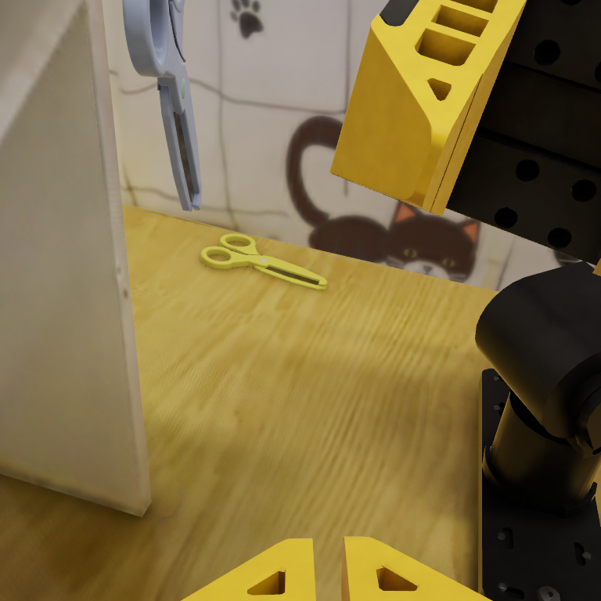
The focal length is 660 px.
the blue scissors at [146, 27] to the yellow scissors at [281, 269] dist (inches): 17
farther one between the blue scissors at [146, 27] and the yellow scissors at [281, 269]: yellow scissors
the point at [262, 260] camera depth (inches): 25
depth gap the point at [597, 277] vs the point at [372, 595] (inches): 11
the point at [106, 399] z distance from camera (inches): 14
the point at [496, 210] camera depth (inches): 8
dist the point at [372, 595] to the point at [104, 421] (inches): 12
